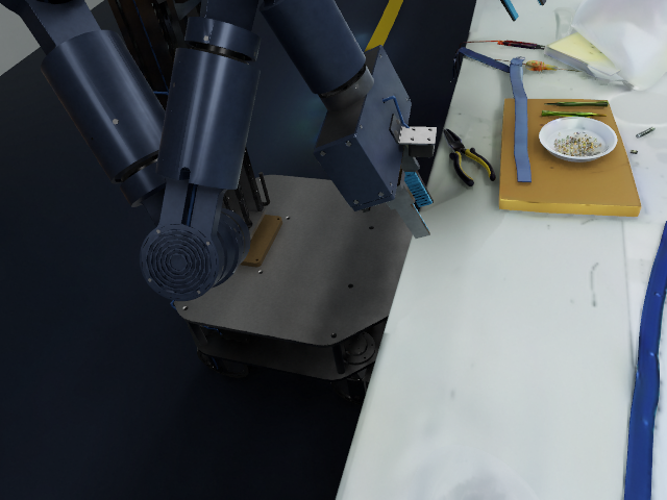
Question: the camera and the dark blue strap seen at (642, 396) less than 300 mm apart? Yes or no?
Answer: No.

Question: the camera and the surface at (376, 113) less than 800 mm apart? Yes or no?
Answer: Yes.

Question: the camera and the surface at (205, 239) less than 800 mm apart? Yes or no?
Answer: Yes.

